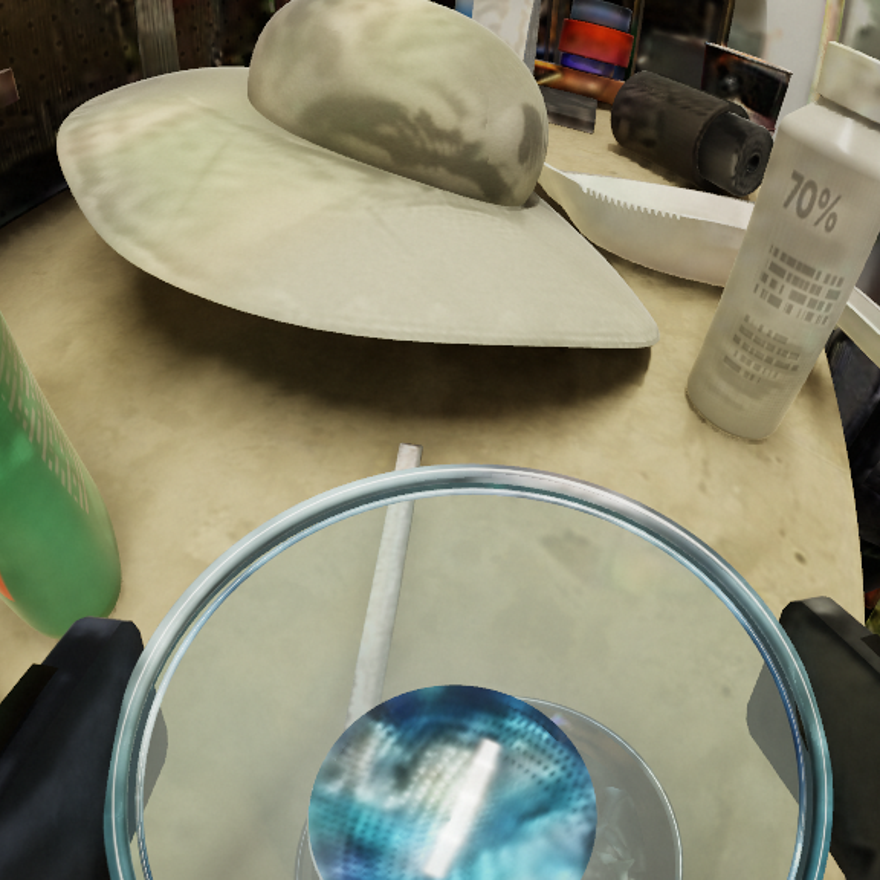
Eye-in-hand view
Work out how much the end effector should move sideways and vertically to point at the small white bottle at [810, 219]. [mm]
138 mm right, 78 mm up
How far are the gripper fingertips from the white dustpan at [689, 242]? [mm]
303 mm
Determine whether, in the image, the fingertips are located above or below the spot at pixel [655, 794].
above
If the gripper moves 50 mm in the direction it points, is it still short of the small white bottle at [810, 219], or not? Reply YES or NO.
YES
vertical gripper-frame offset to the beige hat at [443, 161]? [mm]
104 mm up
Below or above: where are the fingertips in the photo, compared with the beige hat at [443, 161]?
below
